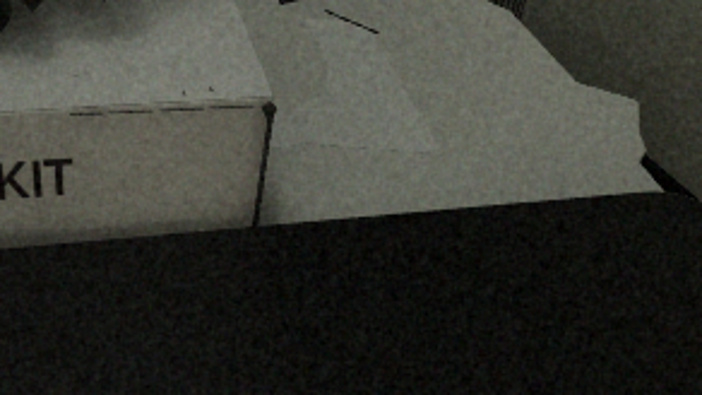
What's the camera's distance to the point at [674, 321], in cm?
about 55cm
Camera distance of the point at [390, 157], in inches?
about 26in
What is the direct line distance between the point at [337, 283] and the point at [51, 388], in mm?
about 175mm
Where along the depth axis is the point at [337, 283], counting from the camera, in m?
about 0.53m
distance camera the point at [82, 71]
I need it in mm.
about 509mm
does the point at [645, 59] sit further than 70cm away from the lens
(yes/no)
yes
